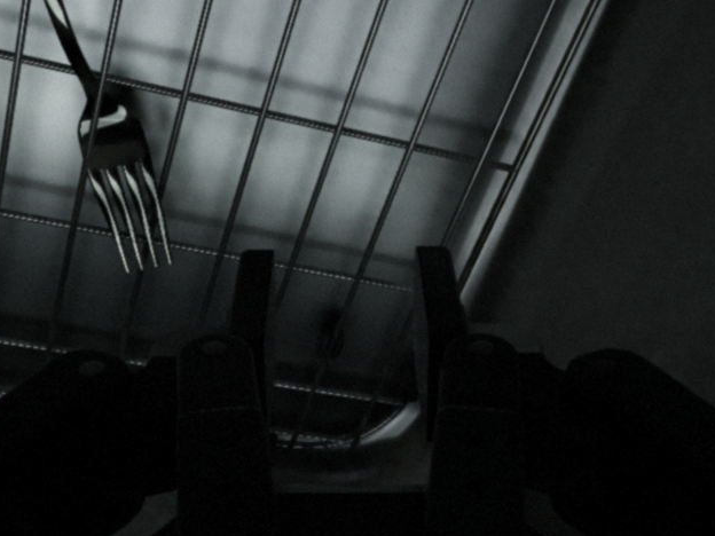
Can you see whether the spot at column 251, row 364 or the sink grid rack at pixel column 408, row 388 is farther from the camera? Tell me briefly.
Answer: The sink grid rack at pixel column 408, row 388 is further.
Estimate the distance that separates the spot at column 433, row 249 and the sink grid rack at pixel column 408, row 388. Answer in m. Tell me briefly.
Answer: About 0.239 m apart.
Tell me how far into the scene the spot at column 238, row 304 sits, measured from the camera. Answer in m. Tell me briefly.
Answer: About 0.178 m.
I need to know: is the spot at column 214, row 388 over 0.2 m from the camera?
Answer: No
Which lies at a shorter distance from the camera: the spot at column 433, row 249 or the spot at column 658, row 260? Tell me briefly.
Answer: The spot at column 433, row 249 is the nearer one.
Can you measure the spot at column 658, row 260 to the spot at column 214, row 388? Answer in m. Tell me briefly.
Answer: About 0.209 m, straight-line.
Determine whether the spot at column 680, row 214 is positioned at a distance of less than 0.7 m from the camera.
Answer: Yes
